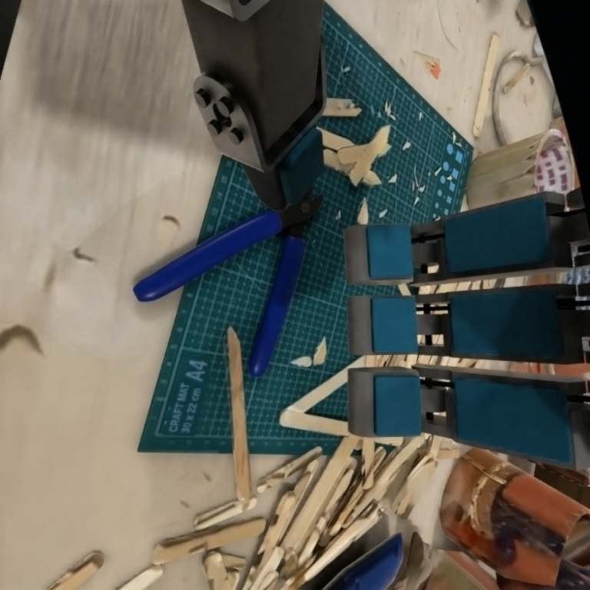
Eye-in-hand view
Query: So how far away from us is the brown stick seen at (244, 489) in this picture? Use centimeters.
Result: 18.6 cm
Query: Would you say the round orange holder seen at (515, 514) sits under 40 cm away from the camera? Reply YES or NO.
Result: YES
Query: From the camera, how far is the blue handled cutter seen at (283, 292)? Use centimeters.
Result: 18.3 cm
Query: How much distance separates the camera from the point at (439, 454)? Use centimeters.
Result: 29.3 cm
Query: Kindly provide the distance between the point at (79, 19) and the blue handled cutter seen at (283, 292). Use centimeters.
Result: 16.5 cm
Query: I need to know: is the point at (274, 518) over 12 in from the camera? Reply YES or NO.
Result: NO
